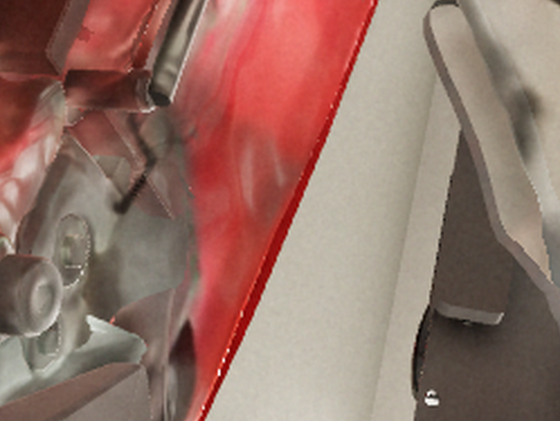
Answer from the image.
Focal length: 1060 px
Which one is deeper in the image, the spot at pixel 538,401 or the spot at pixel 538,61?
The spot at pixel 538,401
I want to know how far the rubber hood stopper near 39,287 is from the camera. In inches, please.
About 11.3 in
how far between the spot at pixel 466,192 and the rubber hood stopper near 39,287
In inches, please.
About 4.5 in
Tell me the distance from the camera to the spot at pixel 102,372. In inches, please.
About 3.2 in
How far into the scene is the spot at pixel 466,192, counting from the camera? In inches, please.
About 11.1 in
